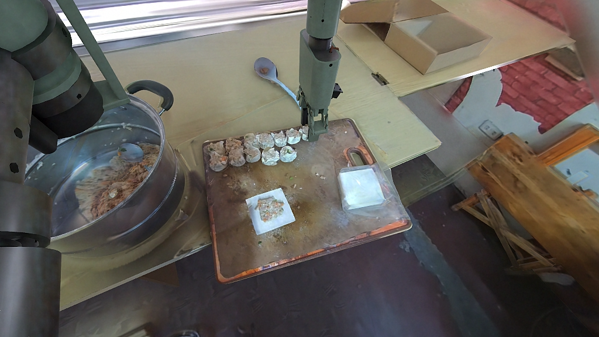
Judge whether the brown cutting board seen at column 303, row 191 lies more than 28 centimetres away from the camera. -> Yes.
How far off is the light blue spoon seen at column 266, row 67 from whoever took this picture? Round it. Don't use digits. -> Sixty-seven centimetres.
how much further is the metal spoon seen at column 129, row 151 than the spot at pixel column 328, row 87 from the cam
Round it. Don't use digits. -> Eleven centimetres.
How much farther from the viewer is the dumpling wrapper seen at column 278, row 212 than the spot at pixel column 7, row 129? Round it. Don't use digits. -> Thirty-one centimetres.
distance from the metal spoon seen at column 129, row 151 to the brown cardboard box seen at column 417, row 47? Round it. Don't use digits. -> Eighty-five centimetres.
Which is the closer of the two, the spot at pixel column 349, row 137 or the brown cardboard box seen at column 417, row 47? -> The spot at pixel column 349, row 137.
